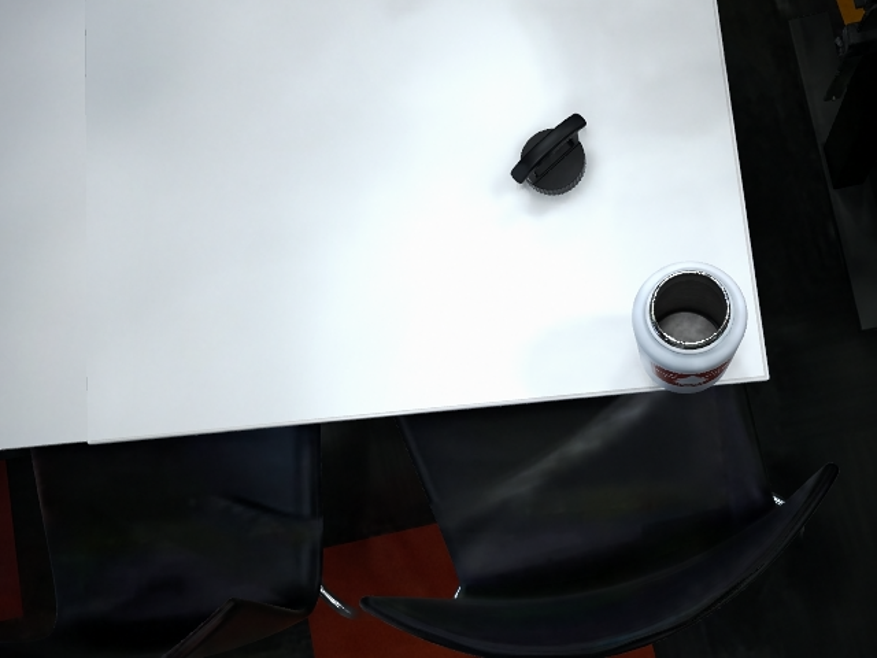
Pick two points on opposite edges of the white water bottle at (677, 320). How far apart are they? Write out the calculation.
Physical size ≈ 8.8 cm
Opposite edges: (634, 299), (736, 350)
Size in pixels = √((736 - 634)² + (350 - 299)²) = 114 px
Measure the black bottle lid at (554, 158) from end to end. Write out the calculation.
Physical size ≈ 9.1 cm
Opposite edges: (538, 191), (577, 113)
Size in pixels = √((577 - 538)² + (191 - 113)²) = 87 px
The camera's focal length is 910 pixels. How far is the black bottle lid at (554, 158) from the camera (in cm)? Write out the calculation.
Depth = focal length · physical size / size in pixels = 910 · 9.1 / 87 = 95.2 cm
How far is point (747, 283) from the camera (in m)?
0.915
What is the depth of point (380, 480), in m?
1.717
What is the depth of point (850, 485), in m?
1.519
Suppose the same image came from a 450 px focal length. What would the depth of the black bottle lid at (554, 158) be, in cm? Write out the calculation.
Depth = focal length · physical size / size in pixels = 450 · 9.1 / 87 = 47.1 cm
